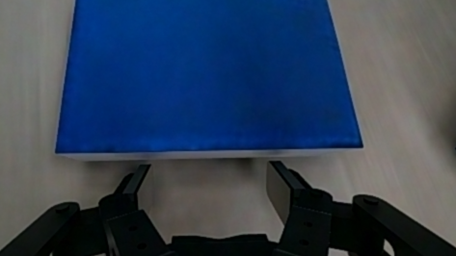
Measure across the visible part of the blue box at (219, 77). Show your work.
True span ≈ 15.6 cm
Endpoints: (66, 66), (348, 87)
Span in pixels = √((348 − 66)² + (87 − 66)²) = 283 px
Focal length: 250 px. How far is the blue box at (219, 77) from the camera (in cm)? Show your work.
Depth = focal length × true span ÷ span in pixels = 250 × 15.6 ÷ 283 = 13.8 cm
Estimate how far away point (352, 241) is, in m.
0.10
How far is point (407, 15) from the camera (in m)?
0.22
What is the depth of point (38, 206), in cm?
14.6
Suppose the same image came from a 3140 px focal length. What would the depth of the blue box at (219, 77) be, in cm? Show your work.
Depth = focal length × true span ÷ span in pixels = 3140 × 15.6 ÷ 283 = 173.1 cm
